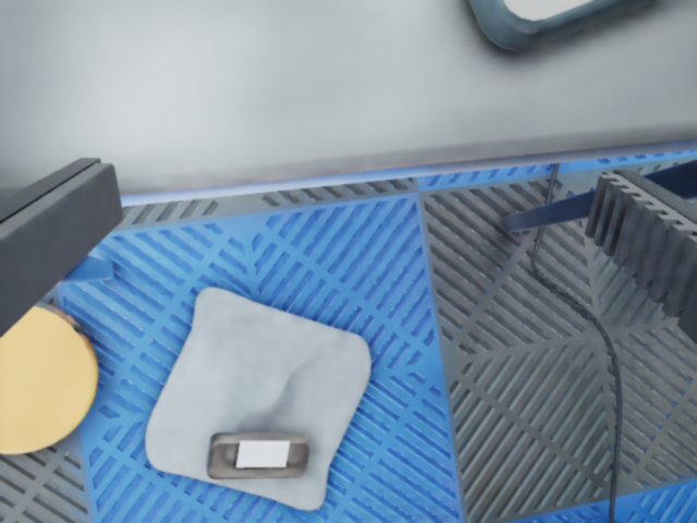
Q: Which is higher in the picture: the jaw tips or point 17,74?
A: In the picture, point 17,74 appears higher than the jaw tips.
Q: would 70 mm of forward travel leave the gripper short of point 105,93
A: nope
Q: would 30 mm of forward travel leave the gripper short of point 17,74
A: yep
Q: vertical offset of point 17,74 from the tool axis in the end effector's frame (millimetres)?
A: The up/down offset of point 17,74 from the tool axis, in the gripper's own frame, is 16 mm up.
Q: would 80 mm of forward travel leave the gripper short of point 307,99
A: nope
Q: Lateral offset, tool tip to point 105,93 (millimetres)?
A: Relative to the jaws, the side-to-side position of point 105,93 is 69 mm left.
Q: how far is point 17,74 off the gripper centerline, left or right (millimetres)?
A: Centering the tool tip on point 17,74 calls for a sideways translation of 93 mm left.
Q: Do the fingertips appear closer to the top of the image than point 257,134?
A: Nope.
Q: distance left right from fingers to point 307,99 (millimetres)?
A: I need to move sideways to line up with point 307,99, and the move is 13 mm left.
